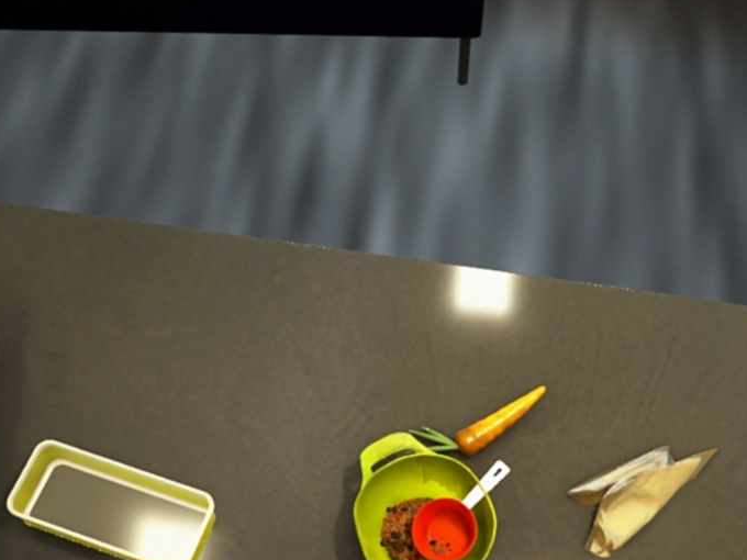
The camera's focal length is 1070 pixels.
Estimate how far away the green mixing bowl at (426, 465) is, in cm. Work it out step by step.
Actual span ≈ 18.9 cm
Edges: (359, 492), (492, 546)
Span in the image = √((492 - 359)² + (546 - 492)²) = 144 px
Depth = focal length × actual span / span in the image = 1070 × 18.9 / 144 = 140.4 cm
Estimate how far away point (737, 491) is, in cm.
150.9
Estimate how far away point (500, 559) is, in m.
1.468
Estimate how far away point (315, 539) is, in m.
1.487
